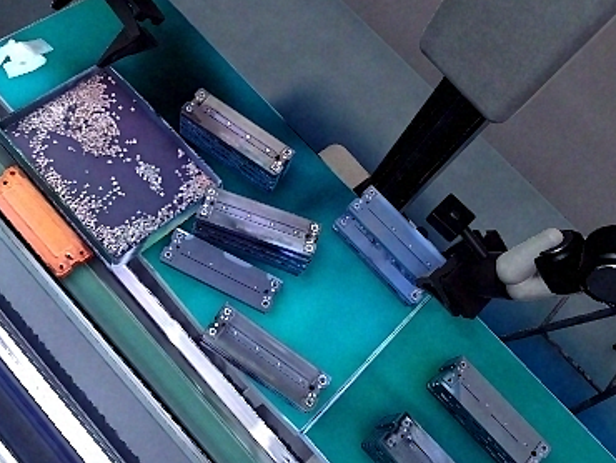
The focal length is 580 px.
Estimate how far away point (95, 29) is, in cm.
91.0
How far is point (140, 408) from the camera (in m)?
0.907
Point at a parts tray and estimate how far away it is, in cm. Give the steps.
Location: (67, 162)
Opposite edges: (50, 90), (171, 229)
Apparent span = sqrt((171 - 50)^2 + (229 - 90)^2) = 184 px
True span: about 27.4 cm
Distance = focal length * true span / apparent span = 580 * 27.4 / 184 = 86.4 cm
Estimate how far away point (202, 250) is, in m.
0.802
